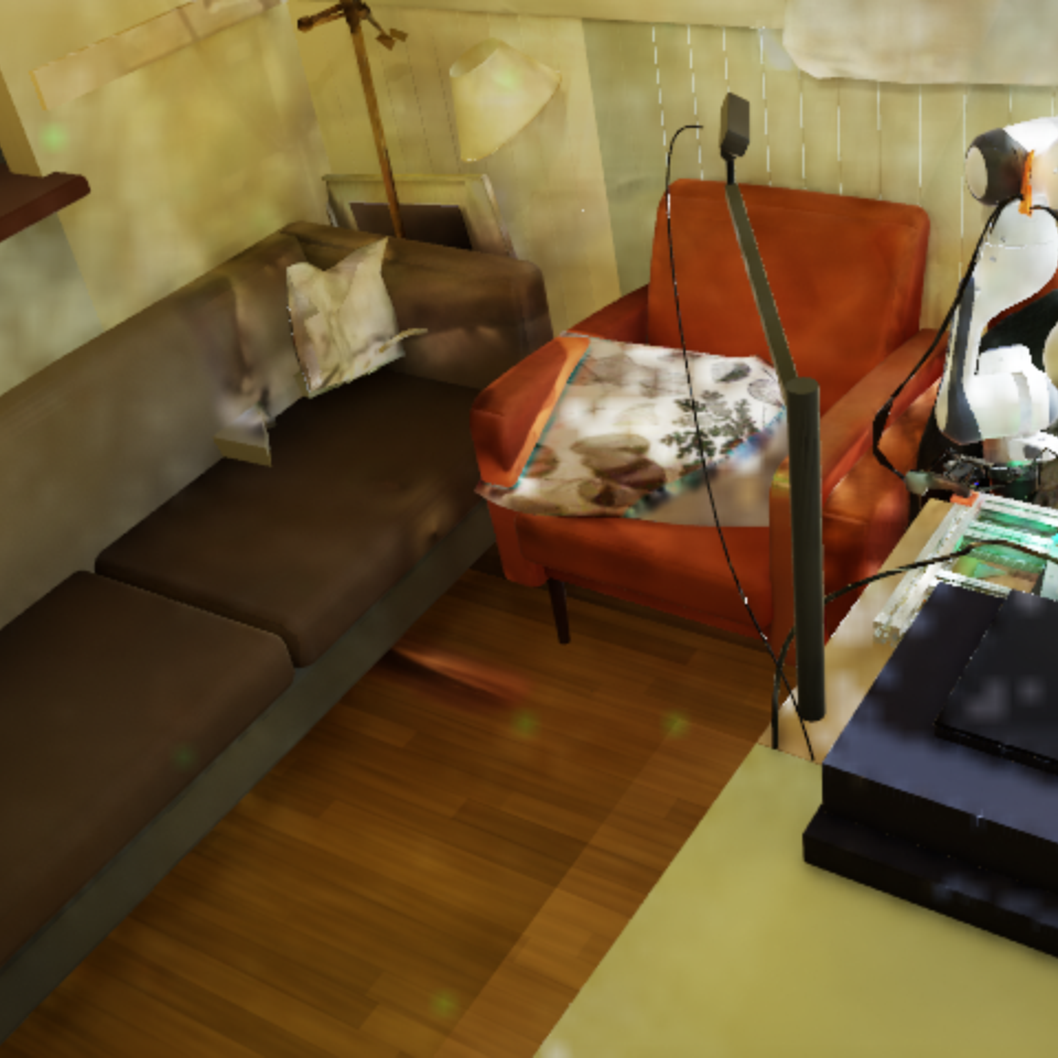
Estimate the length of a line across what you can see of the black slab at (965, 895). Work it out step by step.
Real size ≈ 6.3 cm
Edge pixels: (956, 921), (977, 866)
Size in pixels = sqrt((977 - 956)^2 + (921 - 866)^2) = 59 px
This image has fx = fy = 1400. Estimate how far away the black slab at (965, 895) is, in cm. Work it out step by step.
Depth = focal length * real size / size in pixels = 1400 * 6.3 / 59 = 149.5 cm
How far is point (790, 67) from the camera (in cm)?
275.1
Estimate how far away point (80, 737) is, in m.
2.427
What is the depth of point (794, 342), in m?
2.847
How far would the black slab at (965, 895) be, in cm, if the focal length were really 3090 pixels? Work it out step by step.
Depth = focal length * real size / size in pixels = 3090 * 6.3 / 59 = 329.9 cm
